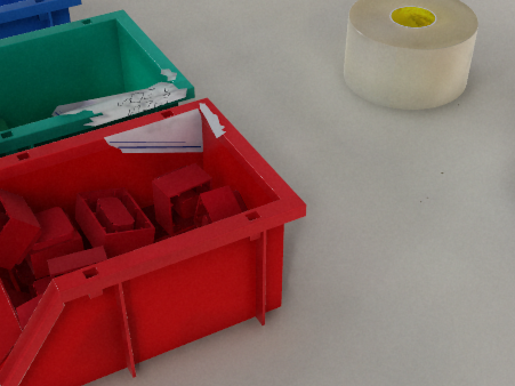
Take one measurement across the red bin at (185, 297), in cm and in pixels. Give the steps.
Actual size ~ 13.5 cm
Edges: (98, 129), (164, 352)
Size in the image = sqrt((164 - 98)**2 + (352 - 129)**2) = 233 px
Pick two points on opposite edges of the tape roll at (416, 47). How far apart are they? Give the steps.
Actual size ~ 9.7 cm
Edges: (346, 42), (472, 55)
Size in the image = sqrt((472 - 346)**2 + (55 - 42)**2) = 127 px
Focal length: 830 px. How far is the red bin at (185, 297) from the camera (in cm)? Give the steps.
Distance from the camera = focal length * actual size / size in the image = 830 * 13.5 / 233 = 48.1 cm
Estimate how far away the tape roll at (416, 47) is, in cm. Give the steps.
Distance from the camera = focal length * actual size / size in the image = 830 * 9.7 / 127 = 63.4 cm
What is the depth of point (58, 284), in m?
0.396
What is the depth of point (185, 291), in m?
0.449
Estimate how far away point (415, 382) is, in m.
0.457
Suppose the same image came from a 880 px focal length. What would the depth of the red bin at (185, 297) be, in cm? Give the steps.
Distance from the camera = focal length * actual size / size in the image = 880 * 13.5 / 233 = 51.0 cm
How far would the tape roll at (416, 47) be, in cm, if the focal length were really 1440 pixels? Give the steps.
Distance from the camera = focal length * actual size / size in the image = 1440 * 9.7 / 127 = 110.0 cm
